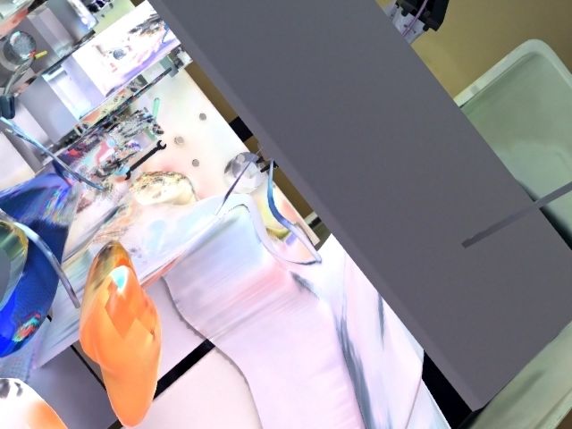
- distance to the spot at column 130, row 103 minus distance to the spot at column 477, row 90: -0.83m
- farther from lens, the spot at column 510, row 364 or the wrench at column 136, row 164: the wrench at column 136, row 164
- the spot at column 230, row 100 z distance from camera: 2.80m
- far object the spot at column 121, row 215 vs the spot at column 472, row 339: the spot at column 121, row 215
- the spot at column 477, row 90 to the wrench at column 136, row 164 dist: 1.04m
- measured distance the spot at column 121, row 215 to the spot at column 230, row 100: 1.59m
